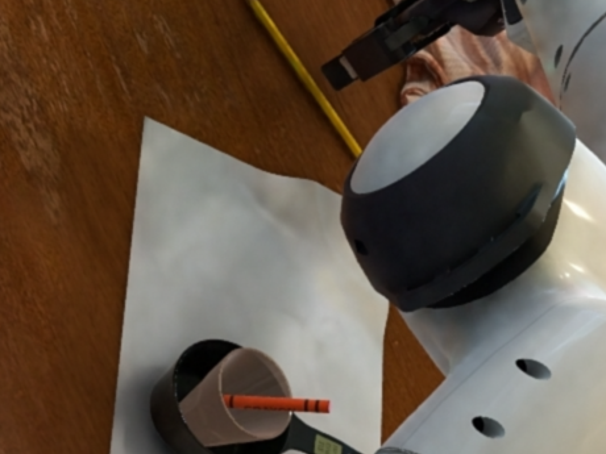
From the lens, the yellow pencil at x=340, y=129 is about one hundred forty-five centimetres away.
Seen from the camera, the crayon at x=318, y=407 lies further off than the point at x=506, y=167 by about forty-six centimetres.
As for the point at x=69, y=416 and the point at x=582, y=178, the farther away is the point at x=69, y=416.
